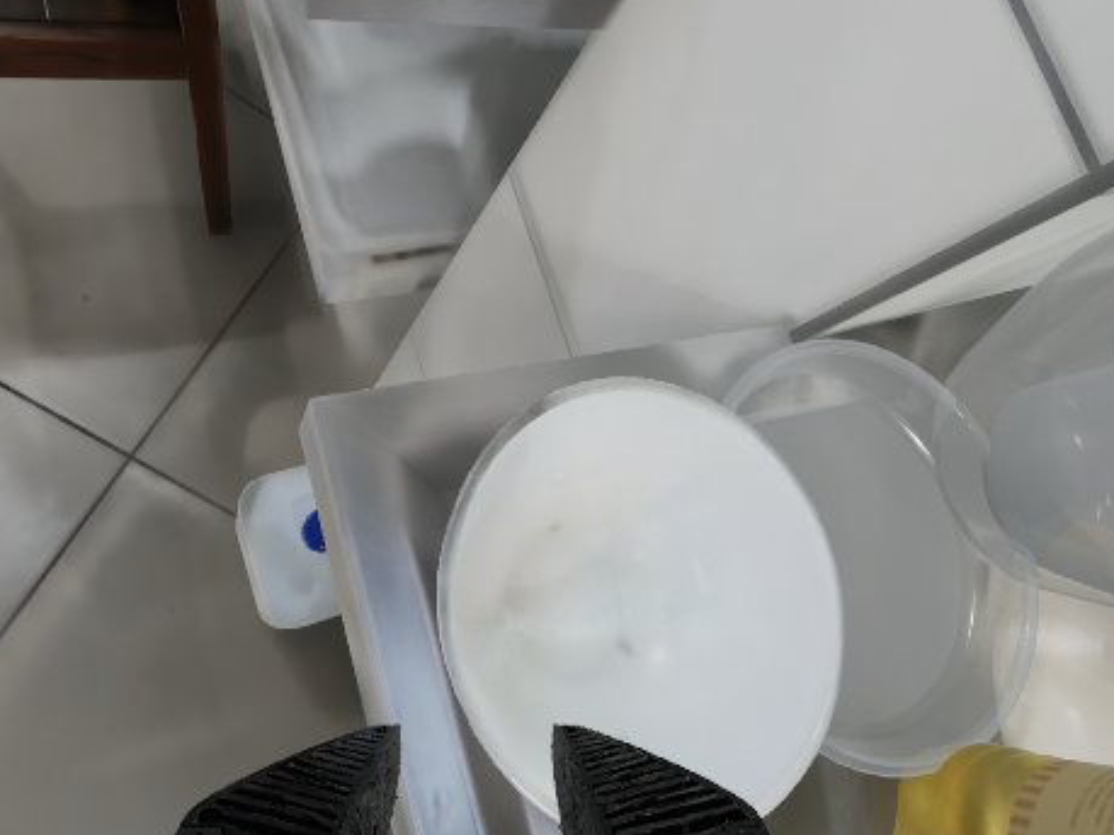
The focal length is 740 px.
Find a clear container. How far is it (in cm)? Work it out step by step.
Pixel: (1059, 413)
Edge pixels: (1098, 238), (1098, 604)
Apparent size = 604 − 238 = 366 px
Physical size ≈ 14.9 cm
Depth = focal length × physical size / apparent size = 740 × 14.9 / 366 = 30.1 cm
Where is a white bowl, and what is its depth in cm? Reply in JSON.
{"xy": [595, 501], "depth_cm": 27.5}
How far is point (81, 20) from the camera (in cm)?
69.6
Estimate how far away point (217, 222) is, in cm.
106.0
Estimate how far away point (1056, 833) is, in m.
0.238
